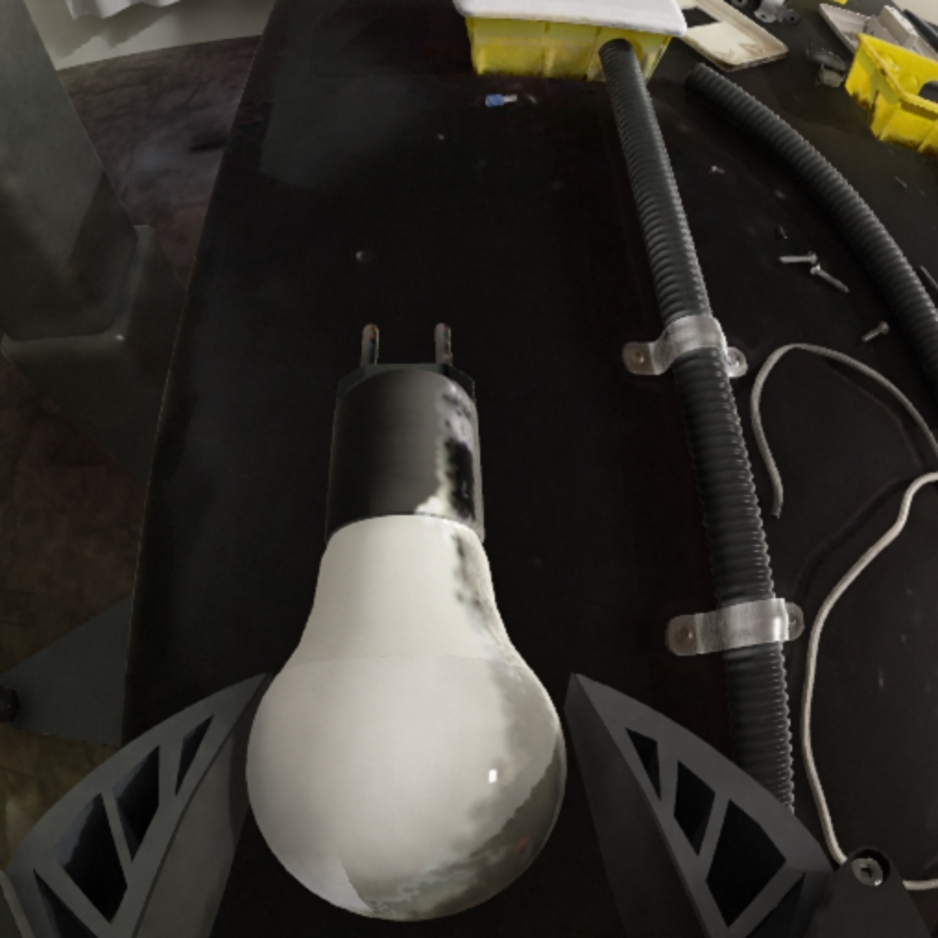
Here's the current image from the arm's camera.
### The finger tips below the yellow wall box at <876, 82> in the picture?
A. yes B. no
A

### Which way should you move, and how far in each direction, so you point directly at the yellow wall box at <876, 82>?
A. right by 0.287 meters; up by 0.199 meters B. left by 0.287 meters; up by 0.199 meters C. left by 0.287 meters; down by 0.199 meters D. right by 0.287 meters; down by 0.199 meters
A

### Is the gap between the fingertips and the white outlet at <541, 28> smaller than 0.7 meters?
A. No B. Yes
B

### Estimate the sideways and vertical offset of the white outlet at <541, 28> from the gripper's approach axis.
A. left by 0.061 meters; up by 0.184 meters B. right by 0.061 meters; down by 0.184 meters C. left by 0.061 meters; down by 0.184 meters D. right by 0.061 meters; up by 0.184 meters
D

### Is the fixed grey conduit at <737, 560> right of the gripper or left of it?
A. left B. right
B

